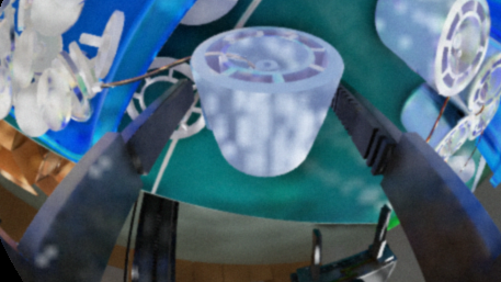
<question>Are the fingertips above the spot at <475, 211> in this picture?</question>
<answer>Yes.</answer>
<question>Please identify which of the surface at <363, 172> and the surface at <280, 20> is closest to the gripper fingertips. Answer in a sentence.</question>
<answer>The surface at <280, 20> is the nearer one.</answer>
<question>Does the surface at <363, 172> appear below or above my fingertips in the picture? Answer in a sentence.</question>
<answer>The surface at <363, 172> appears below the fingertips in the picture.</answer>
